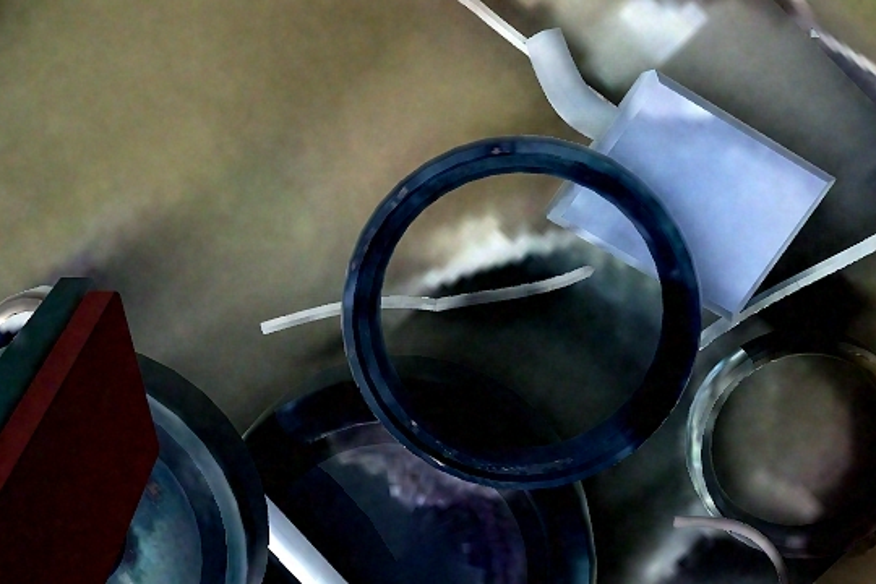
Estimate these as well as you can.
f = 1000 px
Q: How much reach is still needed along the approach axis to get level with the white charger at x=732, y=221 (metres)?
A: 0.07m
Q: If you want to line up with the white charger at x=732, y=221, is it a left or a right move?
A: Right
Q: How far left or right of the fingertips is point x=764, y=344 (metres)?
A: Right by 0.05m
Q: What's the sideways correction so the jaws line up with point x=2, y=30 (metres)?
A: Left by 0.10m
